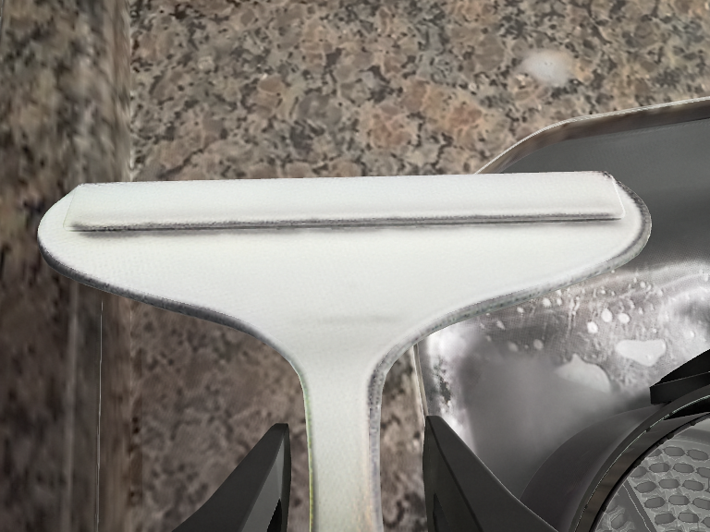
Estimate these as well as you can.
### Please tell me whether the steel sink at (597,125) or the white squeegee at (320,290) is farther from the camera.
the steel sink

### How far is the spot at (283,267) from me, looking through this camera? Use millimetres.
roughly 113 millimetres

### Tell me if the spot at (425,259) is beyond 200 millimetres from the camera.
no

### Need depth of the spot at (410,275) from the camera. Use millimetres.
roughly 111 millimetres

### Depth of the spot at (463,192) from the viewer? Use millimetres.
roughly 119 millimetres

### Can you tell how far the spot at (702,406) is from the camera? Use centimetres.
roughly 29.3 centimetres

